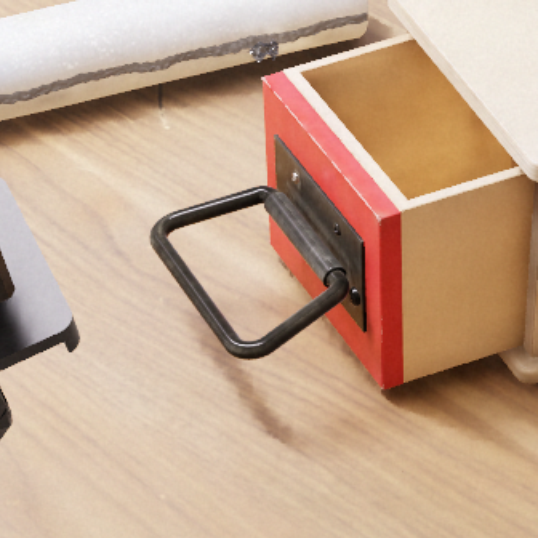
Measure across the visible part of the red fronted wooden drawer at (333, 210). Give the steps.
Actual size ≈ 13.3 cm
Edges: (264, 127), (461, 363)
Size in the image = √((461 − 264)² + (363 − 127)²) = 307 px
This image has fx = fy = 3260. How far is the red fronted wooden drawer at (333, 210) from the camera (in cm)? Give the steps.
Depth = focal length × actual size / size in the image = 3260 × 13.3 / 307 = 141.2 cm
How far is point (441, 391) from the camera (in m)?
1.358
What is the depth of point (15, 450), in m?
1.347
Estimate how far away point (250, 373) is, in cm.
137.5
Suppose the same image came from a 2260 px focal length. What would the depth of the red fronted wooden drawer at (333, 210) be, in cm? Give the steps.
Depth = focal length × actual size / size in the image = 2260 × 13.3 / 307 = 97.9 cm
